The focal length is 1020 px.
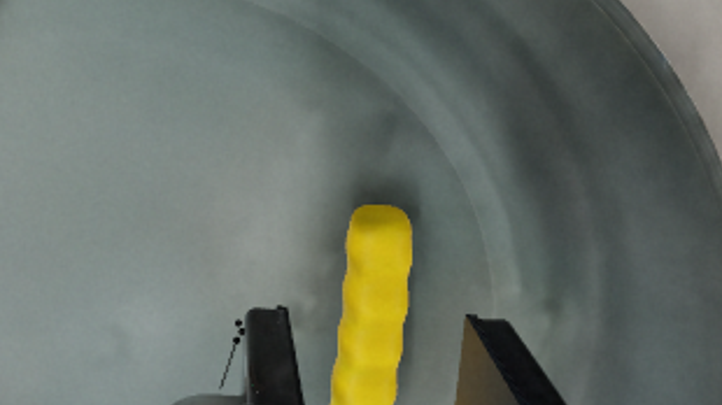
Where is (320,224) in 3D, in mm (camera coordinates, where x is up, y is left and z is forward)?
(-4, 9, 213)

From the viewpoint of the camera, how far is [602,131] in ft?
0.642

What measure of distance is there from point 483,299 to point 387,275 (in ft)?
0.099

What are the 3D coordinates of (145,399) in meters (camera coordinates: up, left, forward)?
(-0.045, 0.049, 0.230)

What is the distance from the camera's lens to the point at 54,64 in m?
0.188

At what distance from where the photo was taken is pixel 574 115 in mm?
201

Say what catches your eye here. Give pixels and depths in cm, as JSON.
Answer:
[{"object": "yellow fry", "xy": [362, 380], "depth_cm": 21.8}]

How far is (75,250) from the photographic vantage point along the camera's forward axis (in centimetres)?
20.9

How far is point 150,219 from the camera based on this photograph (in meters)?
0.208

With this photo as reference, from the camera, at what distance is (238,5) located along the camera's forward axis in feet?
0.615

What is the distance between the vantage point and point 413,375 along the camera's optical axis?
23.5 cm

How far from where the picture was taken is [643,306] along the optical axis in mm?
216

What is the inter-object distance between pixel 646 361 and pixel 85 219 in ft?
0.388
